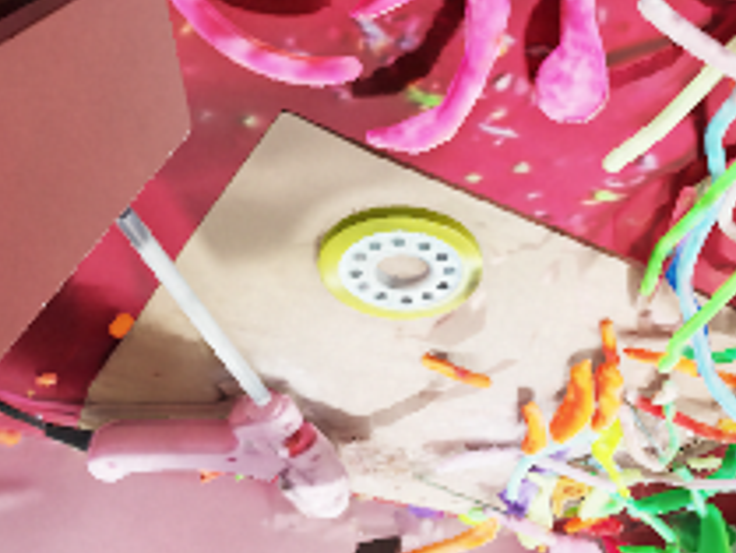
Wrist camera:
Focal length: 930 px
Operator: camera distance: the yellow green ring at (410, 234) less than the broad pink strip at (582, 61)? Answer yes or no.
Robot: no
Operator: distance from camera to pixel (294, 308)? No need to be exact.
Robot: 0.42 metres
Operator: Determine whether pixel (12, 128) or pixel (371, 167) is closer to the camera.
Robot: pixel (12, 128)
